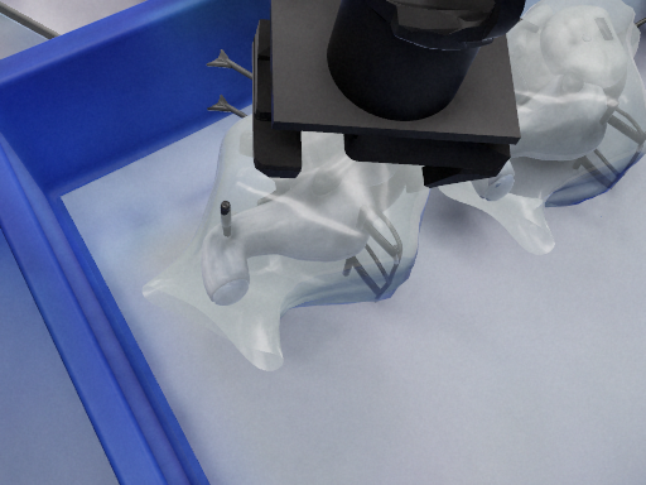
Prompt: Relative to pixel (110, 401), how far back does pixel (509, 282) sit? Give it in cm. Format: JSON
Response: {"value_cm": 11.8}

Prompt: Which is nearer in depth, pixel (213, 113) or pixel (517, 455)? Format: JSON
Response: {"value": "pixel (517, 455)"}

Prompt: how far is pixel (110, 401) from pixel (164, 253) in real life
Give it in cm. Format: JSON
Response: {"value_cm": 14.8}

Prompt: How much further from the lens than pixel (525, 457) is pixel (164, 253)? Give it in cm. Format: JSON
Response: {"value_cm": 7.2}

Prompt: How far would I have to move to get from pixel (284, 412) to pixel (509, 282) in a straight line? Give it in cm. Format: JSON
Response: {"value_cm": 13.8}

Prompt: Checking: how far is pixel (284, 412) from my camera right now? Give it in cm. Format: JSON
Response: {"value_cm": 49.6}

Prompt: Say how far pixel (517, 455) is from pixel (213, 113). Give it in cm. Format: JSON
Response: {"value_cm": 26.7}

